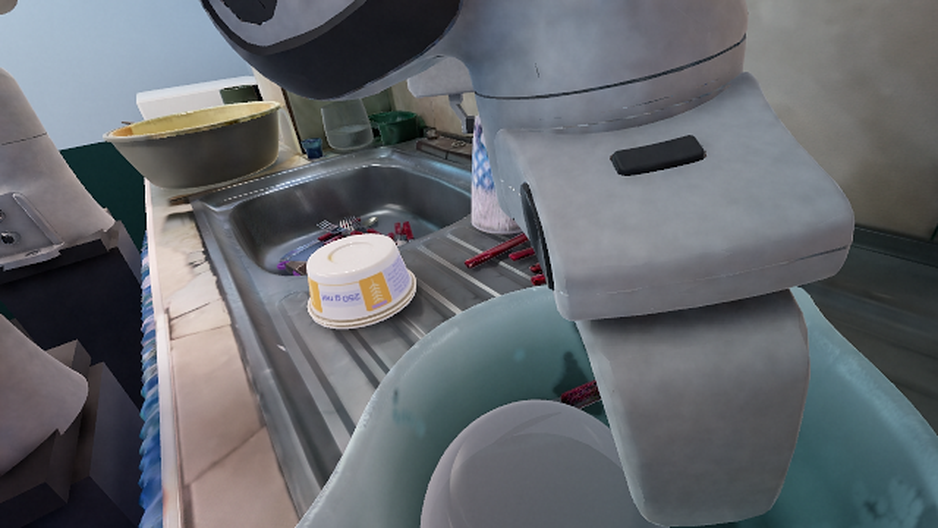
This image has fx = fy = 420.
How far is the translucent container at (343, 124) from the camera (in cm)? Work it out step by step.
True size ≈ 9.9 cm
Edges: (325, 129), (369, 119)
Size in the image = √((369 − 325)² + (129 − 119)²) = 45 px
Distance from the camera = focal length × true size ÷ size in the image = 420 × 9.9 ÷ 45 = 92.4 cm
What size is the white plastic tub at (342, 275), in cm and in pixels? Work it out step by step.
True size ≈ 10.5 cm
Edges: (309, 282), (415, 279)
Size in the image = √((415 − 309)² + (282 − 279)²) = 106 px
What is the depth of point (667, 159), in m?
0.102
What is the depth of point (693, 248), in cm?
8.8
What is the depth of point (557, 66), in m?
0.112
